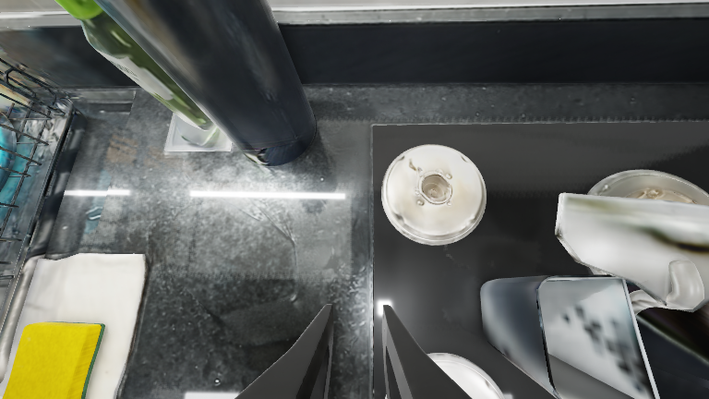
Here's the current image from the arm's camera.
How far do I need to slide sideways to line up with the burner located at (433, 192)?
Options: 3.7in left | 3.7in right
3.7in right
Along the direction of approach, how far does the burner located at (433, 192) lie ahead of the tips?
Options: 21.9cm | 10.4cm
21.9cm
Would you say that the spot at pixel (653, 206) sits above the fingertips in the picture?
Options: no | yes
yes
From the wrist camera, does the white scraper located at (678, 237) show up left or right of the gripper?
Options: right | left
right
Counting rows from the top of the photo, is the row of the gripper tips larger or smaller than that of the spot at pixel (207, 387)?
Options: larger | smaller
smaller
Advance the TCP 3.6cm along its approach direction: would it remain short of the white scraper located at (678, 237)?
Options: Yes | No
Yes
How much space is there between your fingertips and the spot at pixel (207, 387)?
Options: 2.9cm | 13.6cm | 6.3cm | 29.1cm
29.1cm
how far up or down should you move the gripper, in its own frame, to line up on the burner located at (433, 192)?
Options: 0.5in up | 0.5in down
0.5in down
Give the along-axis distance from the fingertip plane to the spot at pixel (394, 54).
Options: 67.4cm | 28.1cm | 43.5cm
28.1cm
